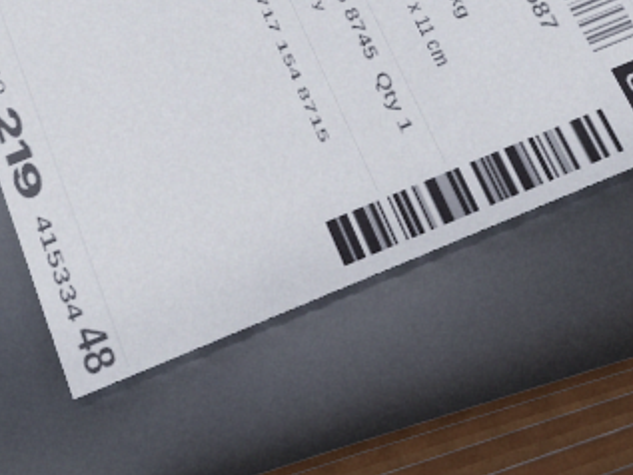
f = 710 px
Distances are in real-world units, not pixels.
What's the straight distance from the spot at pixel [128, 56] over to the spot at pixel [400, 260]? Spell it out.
Two inches.
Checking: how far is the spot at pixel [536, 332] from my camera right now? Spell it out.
Five inches.
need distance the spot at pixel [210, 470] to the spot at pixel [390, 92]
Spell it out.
Three inches.
